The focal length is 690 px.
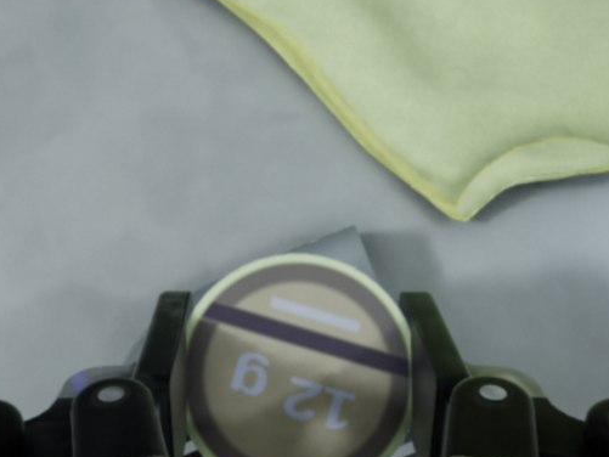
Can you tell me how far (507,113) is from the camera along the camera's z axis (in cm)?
23.5

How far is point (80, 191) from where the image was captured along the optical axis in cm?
24.0

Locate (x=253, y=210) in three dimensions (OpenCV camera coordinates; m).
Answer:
(-0.018, -0.006, 0.242)

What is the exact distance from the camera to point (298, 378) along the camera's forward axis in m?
0.135

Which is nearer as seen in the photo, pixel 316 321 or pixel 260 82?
pixel 316 321

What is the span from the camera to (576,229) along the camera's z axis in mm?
246

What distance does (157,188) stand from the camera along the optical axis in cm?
24.1

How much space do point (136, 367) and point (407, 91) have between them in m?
0.147

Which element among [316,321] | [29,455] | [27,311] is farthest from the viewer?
[27,311]

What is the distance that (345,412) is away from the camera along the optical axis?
135 millimetres

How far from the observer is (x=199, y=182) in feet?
0.793

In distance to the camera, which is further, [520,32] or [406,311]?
[520,32]

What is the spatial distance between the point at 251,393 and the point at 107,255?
122 millimetres

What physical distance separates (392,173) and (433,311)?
11.3 centimetres

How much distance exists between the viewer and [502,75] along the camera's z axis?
0.239 m

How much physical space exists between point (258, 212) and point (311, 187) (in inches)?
0.81

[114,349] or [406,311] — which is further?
[114,349]

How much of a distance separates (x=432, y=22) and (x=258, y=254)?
0.328ft

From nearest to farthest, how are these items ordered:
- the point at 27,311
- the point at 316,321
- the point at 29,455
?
the point at 29,455
the point at 316,321
the point at 27,311

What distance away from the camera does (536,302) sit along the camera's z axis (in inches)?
9.60

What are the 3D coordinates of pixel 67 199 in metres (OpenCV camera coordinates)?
(-0.083, -0.010, 0.239)

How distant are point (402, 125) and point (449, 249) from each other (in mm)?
47

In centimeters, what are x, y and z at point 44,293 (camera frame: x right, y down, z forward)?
(-9.0, 2.3, 23.7)
